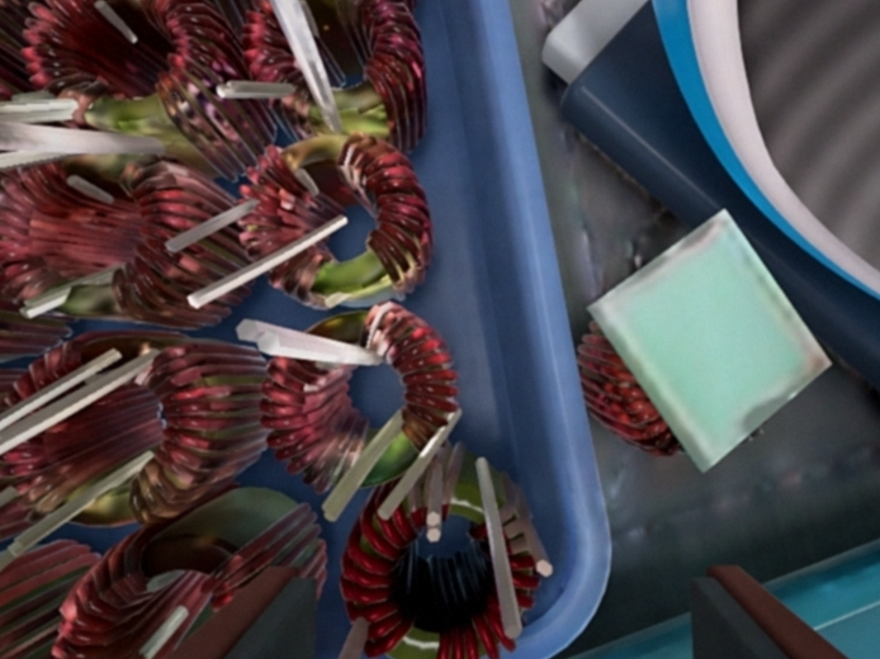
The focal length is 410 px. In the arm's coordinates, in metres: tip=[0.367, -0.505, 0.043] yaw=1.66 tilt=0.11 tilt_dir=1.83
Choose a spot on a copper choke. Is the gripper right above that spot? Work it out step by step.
Copper choke: at (287, 190)
Spot straight below the gripper: (483, 529)
Offset right in the picture ≈ -0.046 m
Offset up in the picture ≈ 0.076 m
Picture right, in the arm's axes = (cos(yaw), sin(yaw)) = (cos(1.66), sin(1.66)) = (-0.089, 0.996)
Picture up, in the arm's axes = (-sin(yaw), cos(yaw)) = (-0.996, -0.089)
Move = offset right × picture right + offset up × picture up = -0.046 × (-0.089, 0.996) + 0.076 × (-0.996, -0.089) = (-0.072, -0.053) m
Target = tip + move = (0.367, -0.505) + (-0.072, -0.053) = (0.295, -0.558) m
Distance to move = √((-0.072)² + (-0.053)²) = 0.089 m
Lined up (within 0.02 m)? 0.089 ≥ 0.02, so no
